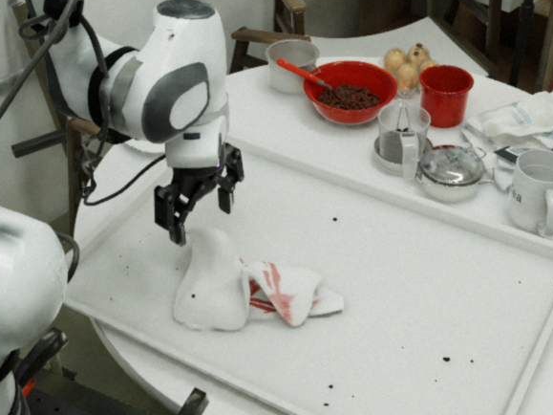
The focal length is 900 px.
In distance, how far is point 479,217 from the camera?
1.358m

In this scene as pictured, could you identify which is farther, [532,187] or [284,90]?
[284,90]

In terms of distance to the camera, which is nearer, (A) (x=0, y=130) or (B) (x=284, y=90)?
(B) (x=284, y=90)

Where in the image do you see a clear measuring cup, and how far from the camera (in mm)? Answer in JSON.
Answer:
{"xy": [393, 149], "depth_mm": 1458}

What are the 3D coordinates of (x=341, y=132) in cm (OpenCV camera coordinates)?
(11.3, -13.1, 157.3)

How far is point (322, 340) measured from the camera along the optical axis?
121.3 cm

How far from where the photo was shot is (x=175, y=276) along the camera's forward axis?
130.1 centimetres

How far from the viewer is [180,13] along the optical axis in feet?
3.281

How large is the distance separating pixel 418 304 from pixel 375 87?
512 millimetres

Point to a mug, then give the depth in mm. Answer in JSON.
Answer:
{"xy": [545, 201], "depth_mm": 1340}

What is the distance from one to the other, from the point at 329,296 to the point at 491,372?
0.234 metres

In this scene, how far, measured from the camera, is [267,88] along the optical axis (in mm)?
1679

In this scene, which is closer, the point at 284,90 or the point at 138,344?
the point at 138,344

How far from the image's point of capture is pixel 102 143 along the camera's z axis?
0.996 meters

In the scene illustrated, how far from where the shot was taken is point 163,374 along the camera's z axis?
46.28 inches

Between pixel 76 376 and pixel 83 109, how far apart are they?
1.191 metres

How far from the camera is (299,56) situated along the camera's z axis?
169.9 centimetres

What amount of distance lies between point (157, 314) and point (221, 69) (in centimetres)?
37.9

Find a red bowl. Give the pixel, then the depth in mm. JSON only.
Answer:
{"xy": [383, 87], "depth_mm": 1619}

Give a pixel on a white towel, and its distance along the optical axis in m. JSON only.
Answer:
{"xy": [212, 279], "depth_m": 1.229}

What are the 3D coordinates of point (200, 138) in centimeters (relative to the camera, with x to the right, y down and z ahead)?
(-9.2, -8.3, 107.3)
